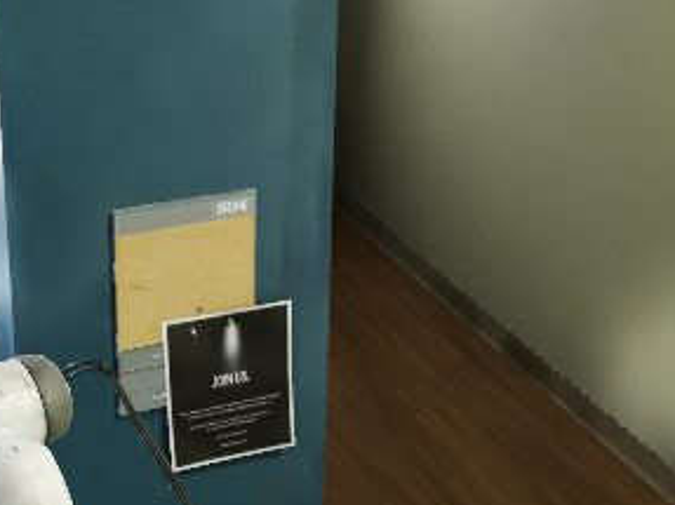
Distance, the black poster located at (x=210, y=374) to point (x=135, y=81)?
0.53 metres.

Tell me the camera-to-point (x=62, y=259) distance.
2.48 metres.

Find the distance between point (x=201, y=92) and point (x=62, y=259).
0.33 metres.

